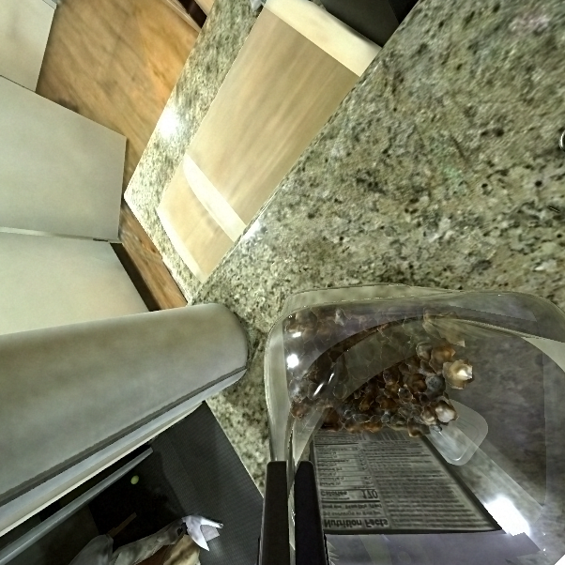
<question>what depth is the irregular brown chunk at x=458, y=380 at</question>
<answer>14.2 centimetres</answer>
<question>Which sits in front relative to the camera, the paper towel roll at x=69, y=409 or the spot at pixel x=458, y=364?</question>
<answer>the spot at pixel x=458, y=364</answer>
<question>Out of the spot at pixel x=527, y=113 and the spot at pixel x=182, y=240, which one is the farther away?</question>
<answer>the spot at pixel x=182, y=240</answer>
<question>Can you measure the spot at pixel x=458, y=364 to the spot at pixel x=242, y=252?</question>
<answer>28.9 centimetres</answer>
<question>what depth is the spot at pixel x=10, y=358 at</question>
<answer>16.6 centimetres</answer>
